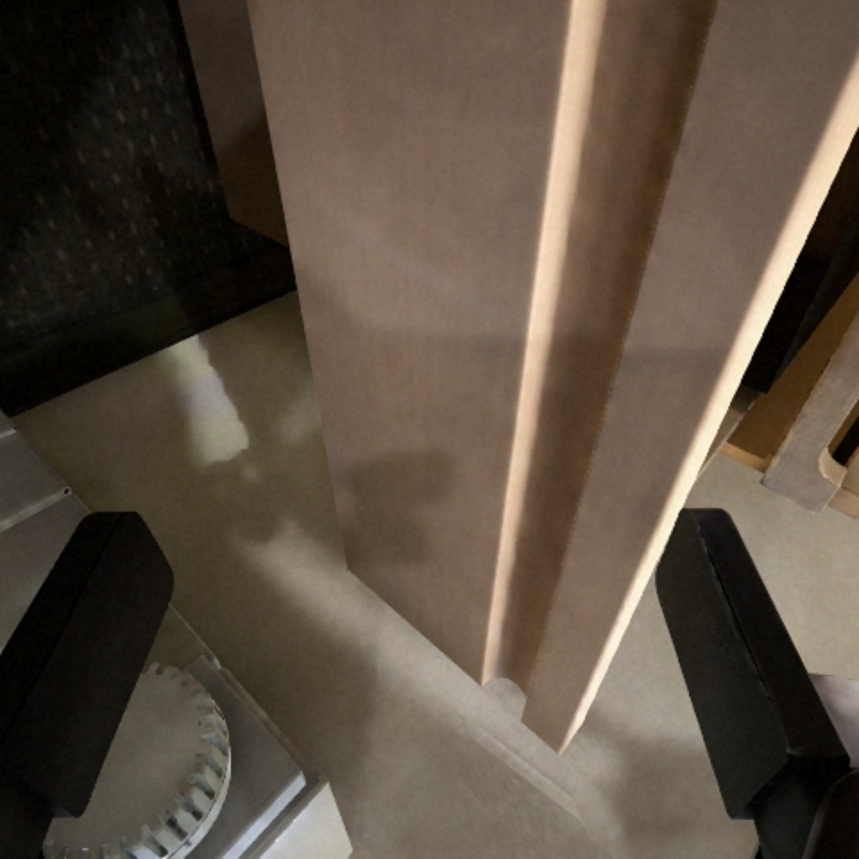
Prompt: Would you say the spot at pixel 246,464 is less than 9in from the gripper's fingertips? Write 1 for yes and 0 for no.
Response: 0

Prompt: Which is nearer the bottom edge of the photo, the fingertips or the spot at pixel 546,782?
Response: The spot at pixel 546,782 is nearer the bottom of the photo than the fingertips.

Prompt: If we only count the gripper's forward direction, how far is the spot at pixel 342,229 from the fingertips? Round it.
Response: About 3in along the axis.

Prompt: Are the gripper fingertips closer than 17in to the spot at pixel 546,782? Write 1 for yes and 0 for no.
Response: 1

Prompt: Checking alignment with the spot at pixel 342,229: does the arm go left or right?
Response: It's left for the spot at pixel 342,229.

